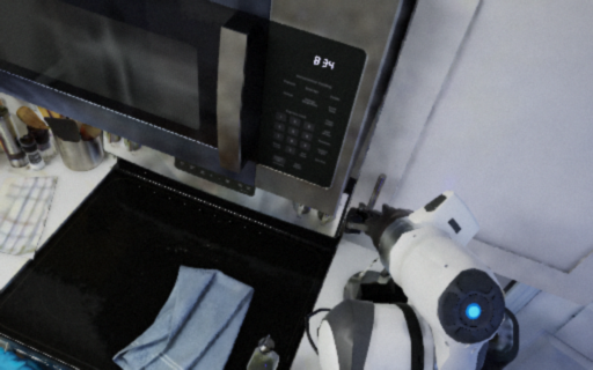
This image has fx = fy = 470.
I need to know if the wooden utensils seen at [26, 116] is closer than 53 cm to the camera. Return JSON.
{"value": false}
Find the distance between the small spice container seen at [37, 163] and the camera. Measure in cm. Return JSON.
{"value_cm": 145}
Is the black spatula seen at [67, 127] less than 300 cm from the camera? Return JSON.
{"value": true}
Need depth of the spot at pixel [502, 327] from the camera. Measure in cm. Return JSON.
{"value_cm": 110}
